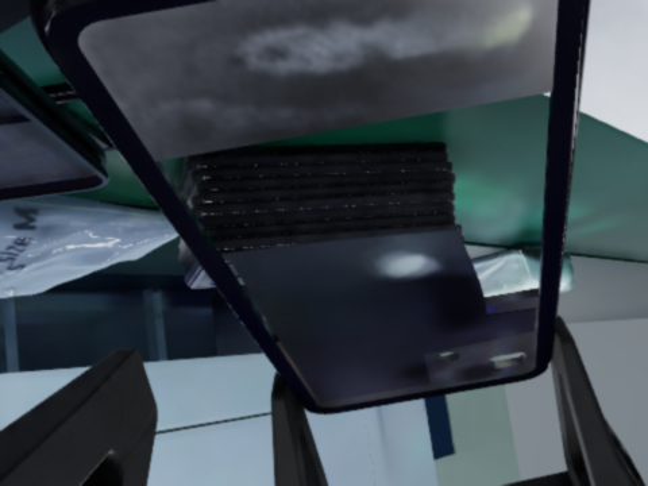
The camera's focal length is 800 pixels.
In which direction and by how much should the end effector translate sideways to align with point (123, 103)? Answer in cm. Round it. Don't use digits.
four centimetres left
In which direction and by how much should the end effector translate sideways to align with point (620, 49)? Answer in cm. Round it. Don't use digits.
nine centimetres right
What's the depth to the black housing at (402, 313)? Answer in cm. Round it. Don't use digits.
eighteen centimetres
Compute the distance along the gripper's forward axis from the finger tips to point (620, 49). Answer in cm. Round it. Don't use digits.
twenty-eight centimetres
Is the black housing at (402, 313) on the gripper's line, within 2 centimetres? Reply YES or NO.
NO
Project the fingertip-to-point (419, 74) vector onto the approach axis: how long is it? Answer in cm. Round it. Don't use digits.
two centimetres
